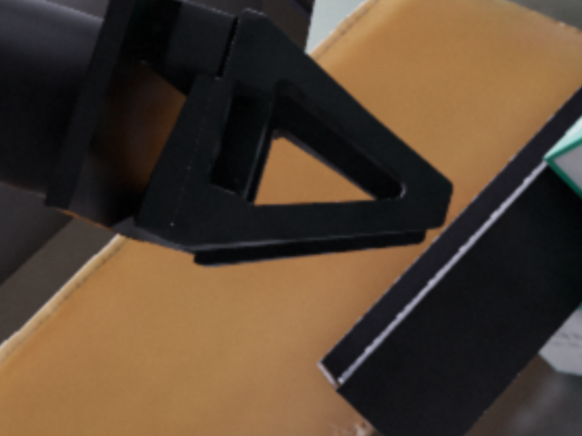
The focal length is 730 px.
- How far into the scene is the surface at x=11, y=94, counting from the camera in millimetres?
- Roughly 208 mm
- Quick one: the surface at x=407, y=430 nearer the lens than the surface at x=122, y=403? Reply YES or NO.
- YES
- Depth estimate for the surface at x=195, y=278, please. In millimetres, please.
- Roughly 400 mm
